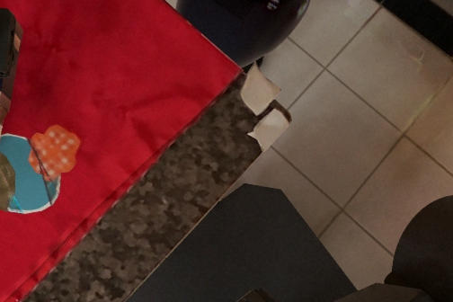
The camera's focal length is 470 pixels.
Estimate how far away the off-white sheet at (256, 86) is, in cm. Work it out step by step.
True size ≈ 4.9 cm
Edge pixels: (241, 102), (266, 77)
Apparent size = √((266 − 241)² + (102 − 77)²) = 35 px
Depth = focal length × true size / apparent size = 470 × 4.9 / 35 = 65.8 cm
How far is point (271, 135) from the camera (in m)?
0.610
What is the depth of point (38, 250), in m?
0.557
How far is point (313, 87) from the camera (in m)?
1.443
